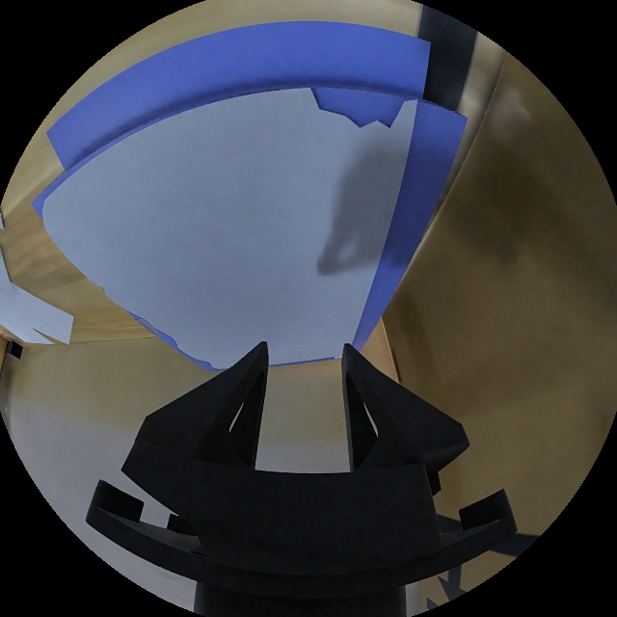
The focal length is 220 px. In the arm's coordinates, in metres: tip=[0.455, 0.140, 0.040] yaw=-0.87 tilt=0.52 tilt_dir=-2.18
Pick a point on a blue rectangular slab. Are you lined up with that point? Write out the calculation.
Blue rectangular slab: pixel (444, 141)
Going straight down, the gripper lands at: (295, 275)
Error right in the image ≈ 0.071 m
Error up in the image ≈ 0.093 m
Image right, in the arm's axes = (cos(yaw), sin(yaw)) = (cos(-0.87), sin(-0.87)) = (0.645, -0.764)
Image up, in the arm's axes = (-sin(yaw), cos(yaw)) = (0.764, 0.645)
Move = error right · image right + error up · image up = 0.071 · (0.645, -0.764) + 0.093 · (0.764, 0.645) = (0.117, 0.006) m
New position = tip + move = (0.455, 0.140) + (0.117, 0.006) = (0.572, 0.146) m
Length of the move = √(0.117² + 0.006²) = 0.117 m
Lined up (within 0.02 m)? 0.117 ≥ 0.02, so no
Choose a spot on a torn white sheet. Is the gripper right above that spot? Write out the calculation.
Torn white sheet: pixel (189, 239)
Going straight down, the gripper lands at: (295, 275)
Error right in the image ≈ -0.057 m
Error up in the image ≈ 0.041 m
Image right, in the arm's axes = (cos(yaw), sin(yaw)) = (cos(-0.87), sin(-0.87)) = (0.645, -0.764)
Image up, in the arm's axes = (-sin(yaw), cos(yaw)) = (0.764, 0.645)
Move = error right · image right + error up · image up = -0.057 · (0.645, -0.764) + 0.041 · (0.764, 0.645) = (-0.005, 0.070) m
New position = tip + move = (0.455, 0.140) + (-0.005, 0.070) = (0.450, 0.210) m
Length of the move = √((-0.005)² + 0.070²) = 0.070 m
Lined up (within 0.02 m)? 0.070 ≥ 0.02, so no
